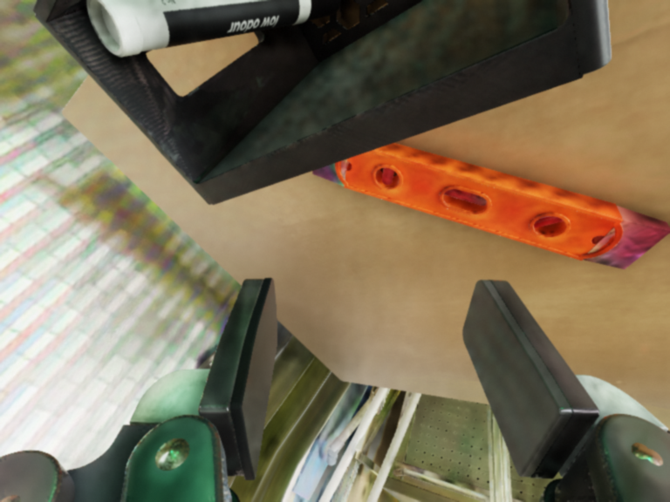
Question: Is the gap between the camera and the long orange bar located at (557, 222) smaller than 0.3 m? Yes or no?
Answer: Yes.

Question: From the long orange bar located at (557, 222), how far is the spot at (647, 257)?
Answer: ~0.068 m.

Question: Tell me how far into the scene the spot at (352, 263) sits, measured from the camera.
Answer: ~0.365 m.

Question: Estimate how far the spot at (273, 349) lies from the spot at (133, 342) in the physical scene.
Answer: ~0.630 m.

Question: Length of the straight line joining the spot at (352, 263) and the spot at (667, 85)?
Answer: ~0.265 m.

